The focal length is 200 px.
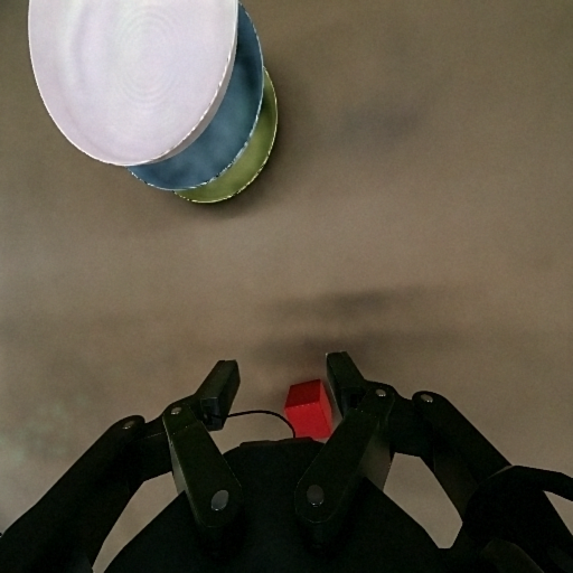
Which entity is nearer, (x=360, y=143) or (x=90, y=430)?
(x=360, y=143)

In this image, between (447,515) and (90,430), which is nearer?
(447,515)

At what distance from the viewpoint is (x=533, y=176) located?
210mm

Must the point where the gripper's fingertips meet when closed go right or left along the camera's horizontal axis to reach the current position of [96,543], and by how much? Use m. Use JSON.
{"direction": "left", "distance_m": 0.062}

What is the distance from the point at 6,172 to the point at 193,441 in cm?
60.3

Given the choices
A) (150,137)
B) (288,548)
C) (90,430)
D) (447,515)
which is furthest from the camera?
(90,430)

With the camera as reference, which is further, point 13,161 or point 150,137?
point 13,161

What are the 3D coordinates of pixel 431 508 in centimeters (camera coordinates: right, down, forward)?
(20.9, 32.1, 28.3)

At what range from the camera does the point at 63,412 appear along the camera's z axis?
413 millimetres

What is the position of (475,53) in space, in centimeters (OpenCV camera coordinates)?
(19.7, -24.4, 20.5)

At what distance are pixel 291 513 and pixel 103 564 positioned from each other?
0.83 meters

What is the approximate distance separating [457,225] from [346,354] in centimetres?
21.3

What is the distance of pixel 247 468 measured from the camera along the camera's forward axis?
68 mm

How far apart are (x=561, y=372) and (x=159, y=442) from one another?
405 millimetres

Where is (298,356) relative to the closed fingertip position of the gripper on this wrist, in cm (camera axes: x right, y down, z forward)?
(2.0, 4.0, 12.5)

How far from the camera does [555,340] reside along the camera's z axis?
0.23m

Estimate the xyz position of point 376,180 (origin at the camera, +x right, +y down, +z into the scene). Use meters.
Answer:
(0.110, -0.129, 0.239)

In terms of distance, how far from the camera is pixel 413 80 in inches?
8.59

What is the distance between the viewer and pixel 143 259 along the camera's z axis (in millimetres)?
320

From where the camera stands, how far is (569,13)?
188mm

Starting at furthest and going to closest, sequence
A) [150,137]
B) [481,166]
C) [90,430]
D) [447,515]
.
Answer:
[90,430], [447,515], [481,166], [150,137]

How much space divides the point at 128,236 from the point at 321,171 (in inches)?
12.51

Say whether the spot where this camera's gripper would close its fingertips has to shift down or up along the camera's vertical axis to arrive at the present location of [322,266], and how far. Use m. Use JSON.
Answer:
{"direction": "up", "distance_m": 0.090}

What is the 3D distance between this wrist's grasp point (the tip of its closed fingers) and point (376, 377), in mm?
178

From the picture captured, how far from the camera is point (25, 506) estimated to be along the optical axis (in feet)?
1.60

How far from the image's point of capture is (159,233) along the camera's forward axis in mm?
308

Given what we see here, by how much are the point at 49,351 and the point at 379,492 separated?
612 mm
